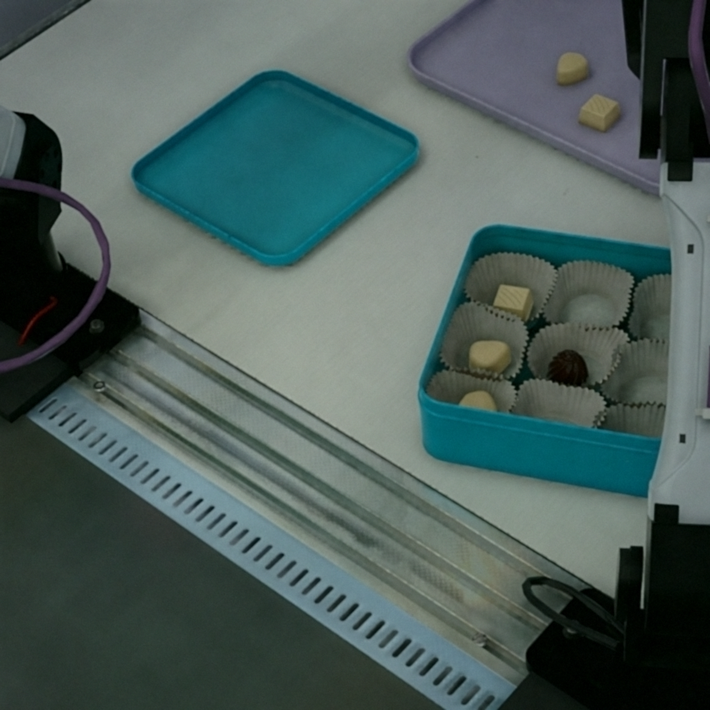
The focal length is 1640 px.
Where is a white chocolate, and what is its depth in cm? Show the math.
Pixel: (573, 73)
Endpoints: (572, 52), (572, 84)
Span in the image = 84 - 52 = 32 px
Physical span ≈ 2.8 cm
Depth = focal length · physical span / span in the image = 1640 · 2.8 / 32 = 143.5 cm
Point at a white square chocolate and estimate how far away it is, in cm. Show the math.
Pixel: (600, 120)
Endpoints: (583, 106), (617, 120)
Span in the image = √((617 - 583)² + (120 - 106)²) = 37 px
Physical span ≈ 3.2 cm
Depth = focal length · physical span / span in the image = 1640 · 3.2 / 37 = 141.8 cm
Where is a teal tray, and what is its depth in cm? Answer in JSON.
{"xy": [287, 175], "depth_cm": 135.7}
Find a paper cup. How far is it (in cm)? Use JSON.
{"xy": [531, 270], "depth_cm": 122.2}
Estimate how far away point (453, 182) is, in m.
1.33
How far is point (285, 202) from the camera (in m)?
1.33
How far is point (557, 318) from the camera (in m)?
1.21
